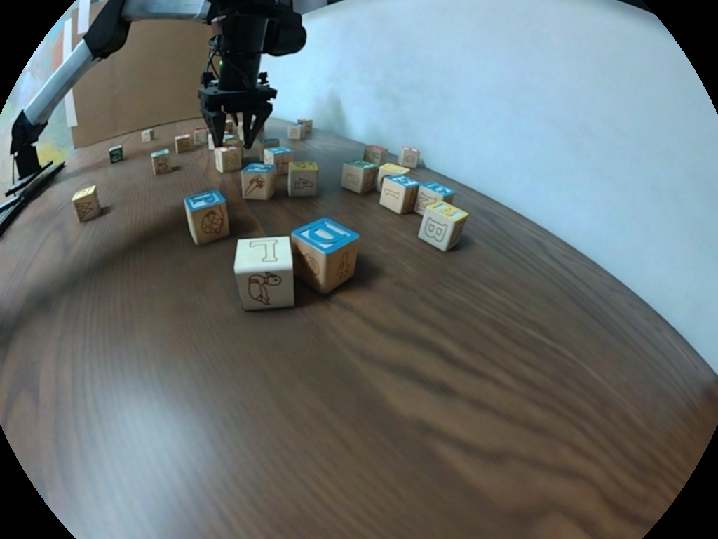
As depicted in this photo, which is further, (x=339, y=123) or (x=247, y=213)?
(x=339, y=123)

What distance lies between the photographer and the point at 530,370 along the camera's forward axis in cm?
13.1

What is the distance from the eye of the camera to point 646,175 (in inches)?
6.98

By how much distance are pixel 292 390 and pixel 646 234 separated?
417mm

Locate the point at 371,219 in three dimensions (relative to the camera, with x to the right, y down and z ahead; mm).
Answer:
(12, -48, 252)

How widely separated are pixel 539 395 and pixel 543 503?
63 millimetres

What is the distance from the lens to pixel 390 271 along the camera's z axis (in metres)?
0.19

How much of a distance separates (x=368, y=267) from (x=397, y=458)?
12.9cm

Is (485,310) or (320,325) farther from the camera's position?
(485,310)

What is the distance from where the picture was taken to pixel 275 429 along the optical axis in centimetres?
9.4

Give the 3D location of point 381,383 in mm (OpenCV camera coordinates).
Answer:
(11, 54, 120)

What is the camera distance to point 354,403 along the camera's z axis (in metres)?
0.11

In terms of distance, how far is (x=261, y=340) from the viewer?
13.0cm

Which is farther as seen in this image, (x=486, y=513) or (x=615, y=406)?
(x=615, y=406)

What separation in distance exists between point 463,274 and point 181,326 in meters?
0.20

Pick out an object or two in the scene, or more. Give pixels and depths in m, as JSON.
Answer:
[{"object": "letter block", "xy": [327, 269], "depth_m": 0.151}, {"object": "white block", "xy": [263, 273], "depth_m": 0.130}]

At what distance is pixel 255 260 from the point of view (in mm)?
132

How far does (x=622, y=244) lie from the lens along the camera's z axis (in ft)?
0.76
